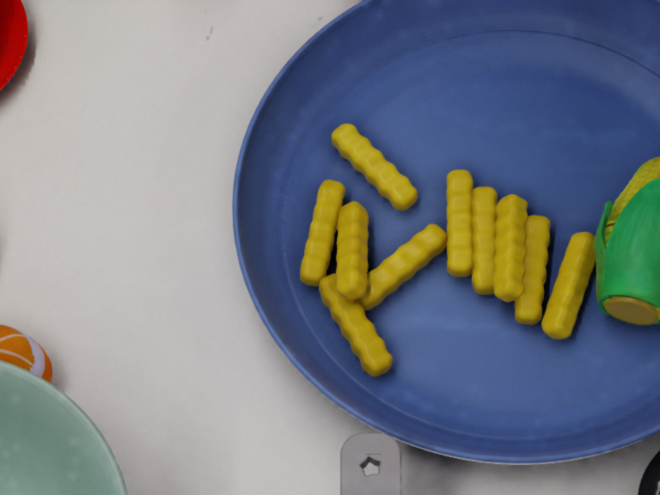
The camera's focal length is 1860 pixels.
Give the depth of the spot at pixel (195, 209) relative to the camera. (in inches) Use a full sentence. In camera coordinates, the spot at pixel (195, 209) has a depth of 34.2 inches.
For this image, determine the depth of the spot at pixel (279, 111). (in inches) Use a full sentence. Seen from the camera, the spot at pixel (279, 111) lies at a depth of 33.9 inches.
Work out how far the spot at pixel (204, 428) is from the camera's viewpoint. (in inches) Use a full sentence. The spot at pixel (204, 428) appears at a camera distance of 32.2 inches.
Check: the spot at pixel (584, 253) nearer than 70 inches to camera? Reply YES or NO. YES
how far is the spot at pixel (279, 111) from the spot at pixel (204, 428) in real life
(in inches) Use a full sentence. Going straight from the spot at pixel (204, 428) to the spot at pixel (279, 111) covers 6.0 inches.
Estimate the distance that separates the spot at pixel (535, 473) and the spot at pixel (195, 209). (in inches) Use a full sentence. Measured in 3D, the distance from the spot at pixel (535, 473) to the spot at pixel (195, 209) is 8.0 inches.
